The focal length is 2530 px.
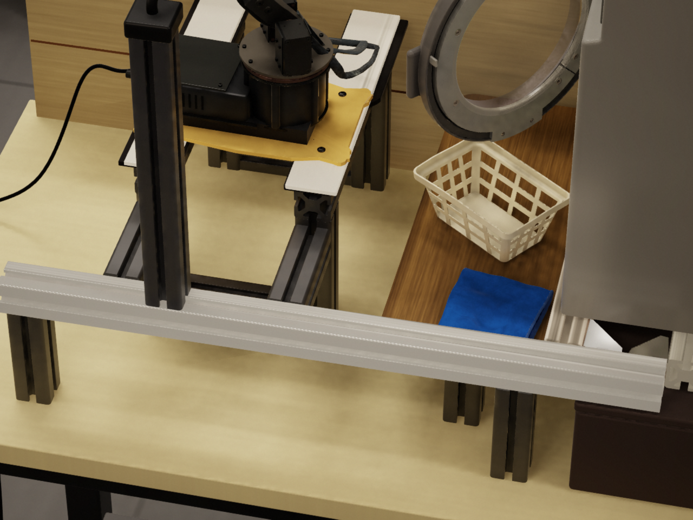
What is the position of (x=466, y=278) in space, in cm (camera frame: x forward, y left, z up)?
(265.4, -12.6, -1.9)

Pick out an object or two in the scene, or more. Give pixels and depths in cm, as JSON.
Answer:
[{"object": "white plastic basket", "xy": [504, 232], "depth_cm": 263.6}]

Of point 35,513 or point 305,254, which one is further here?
point 35,513

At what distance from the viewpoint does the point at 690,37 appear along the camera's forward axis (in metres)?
2.322

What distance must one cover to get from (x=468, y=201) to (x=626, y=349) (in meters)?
0.276

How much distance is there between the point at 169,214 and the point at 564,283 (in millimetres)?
403

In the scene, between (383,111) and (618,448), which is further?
(383,111)

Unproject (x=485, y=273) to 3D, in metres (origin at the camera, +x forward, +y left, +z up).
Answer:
(2.661, -0.146, -0.014)

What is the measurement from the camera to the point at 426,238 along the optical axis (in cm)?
272.6

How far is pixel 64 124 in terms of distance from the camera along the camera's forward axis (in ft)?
9.285

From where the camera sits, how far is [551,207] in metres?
2.667

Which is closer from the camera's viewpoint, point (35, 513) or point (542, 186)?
point (542, 186)

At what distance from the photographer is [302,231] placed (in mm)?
2678

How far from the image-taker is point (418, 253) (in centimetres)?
270.7

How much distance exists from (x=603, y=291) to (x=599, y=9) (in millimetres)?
310

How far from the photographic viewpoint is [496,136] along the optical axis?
270.0 cm

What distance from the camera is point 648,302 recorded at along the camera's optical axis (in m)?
2.539

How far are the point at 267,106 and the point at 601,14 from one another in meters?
0.459
